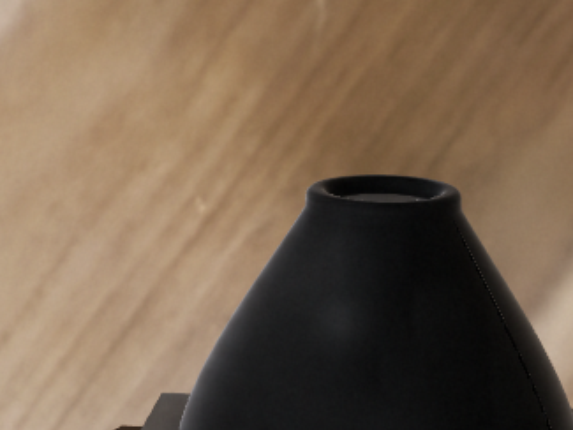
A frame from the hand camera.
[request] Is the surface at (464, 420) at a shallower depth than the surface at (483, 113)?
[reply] yes
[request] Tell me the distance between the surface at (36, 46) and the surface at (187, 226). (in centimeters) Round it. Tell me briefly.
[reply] 4 centimeters
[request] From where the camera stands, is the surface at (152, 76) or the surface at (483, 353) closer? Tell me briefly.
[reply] The closer one is the surface at (483, 353).
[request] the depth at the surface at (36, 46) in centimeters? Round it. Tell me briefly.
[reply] It's 21 centimeters away.
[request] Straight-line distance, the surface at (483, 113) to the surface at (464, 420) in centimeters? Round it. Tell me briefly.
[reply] The distance is about 9 centimeters.
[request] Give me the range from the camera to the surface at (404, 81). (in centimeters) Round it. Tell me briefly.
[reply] Approximately 20 centimeters.
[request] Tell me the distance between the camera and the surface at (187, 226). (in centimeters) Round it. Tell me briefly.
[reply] Roughly 21 centimeters from the viewpoint.
